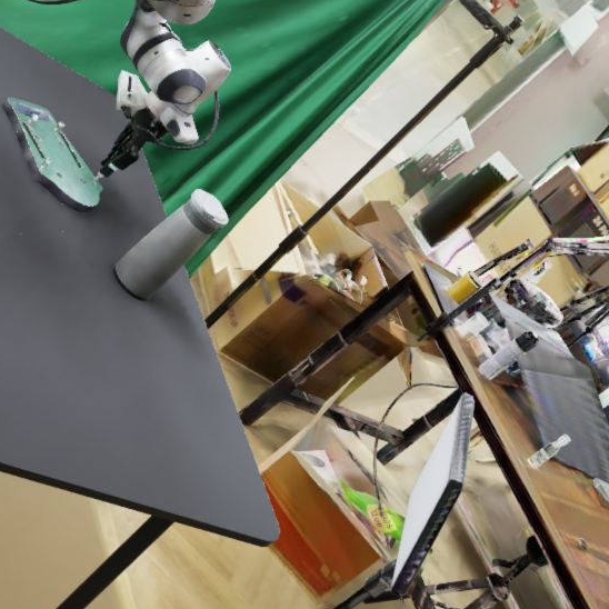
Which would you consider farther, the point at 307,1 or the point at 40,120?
the point at 307,1

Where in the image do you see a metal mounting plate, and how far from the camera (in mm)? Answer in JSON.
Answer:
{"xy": [73, 172], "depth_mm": 2659}

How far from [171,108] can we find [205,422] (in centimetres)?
62.6

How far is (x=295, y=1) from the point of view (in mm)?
3006

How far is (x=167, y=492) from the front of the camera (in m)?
2.19

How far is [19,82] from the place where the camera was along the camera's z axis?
2.79 metres

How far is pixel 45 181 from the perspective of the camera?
256.3 cm

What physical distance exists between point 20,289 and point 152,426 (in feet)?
1.08

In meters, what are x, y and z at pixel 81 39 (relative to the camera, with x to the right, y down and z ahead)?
(-0.516, -0.614, 3.046)

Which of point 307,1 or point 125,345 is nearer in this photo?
point 125,345

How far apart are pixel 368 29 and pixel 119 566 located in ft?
4.43

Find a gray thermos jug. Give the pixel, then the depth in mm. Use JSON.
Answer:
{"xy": [139, 268], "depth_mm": 2520}

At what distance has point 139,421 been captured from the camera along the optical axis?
2.27 metres

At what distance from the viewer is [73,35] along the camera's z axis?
304.0cm

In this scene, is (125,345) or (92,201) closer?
(125,345)

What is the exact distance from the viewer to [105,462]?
6.929ft

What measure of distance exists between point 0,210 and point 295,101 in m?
0.91

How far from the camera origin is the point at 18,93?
2755mm

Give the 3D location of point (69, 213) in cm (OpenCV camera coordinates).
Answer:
(-46.1, -17.8, 257.7)
